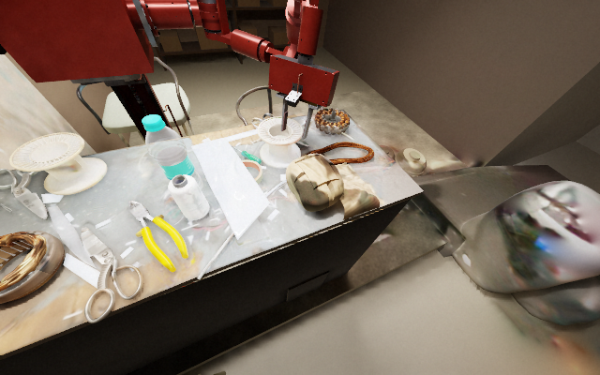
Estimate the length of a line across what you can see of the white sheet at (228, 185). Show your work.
Real size ≈ 11.2 cm
Edges: (213, 193), (251, 174)
Size in the image = √((251 − 213)² + (193 − 174)²) = 42 px
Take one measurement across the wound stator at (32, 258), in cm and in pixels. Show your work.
Real size ≈ 12.5 cm
Edges: (32, 230), (32, 292)
Size in the image = 292 − 230 = 62 px
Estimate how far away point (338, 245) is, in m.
0.743
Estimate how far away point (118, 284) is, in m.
0.416
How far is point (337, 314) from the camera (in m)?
1.322
